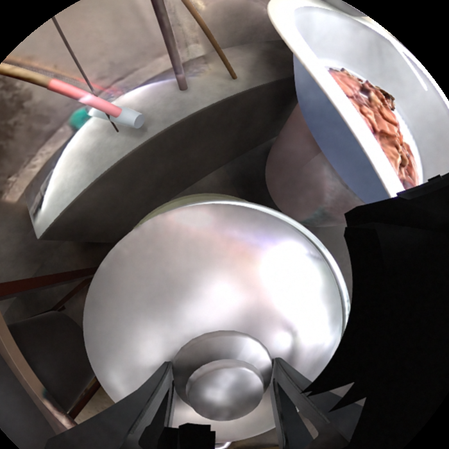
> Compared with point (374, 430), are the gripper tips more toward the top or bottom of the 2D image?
Top.
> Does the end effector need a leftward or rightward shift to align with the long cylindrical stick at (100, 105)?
Left.
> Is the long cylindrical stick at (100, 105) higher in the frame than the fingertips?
Yes.
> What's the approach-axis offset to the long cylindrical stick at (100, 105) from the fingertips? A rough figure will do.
23 cm.
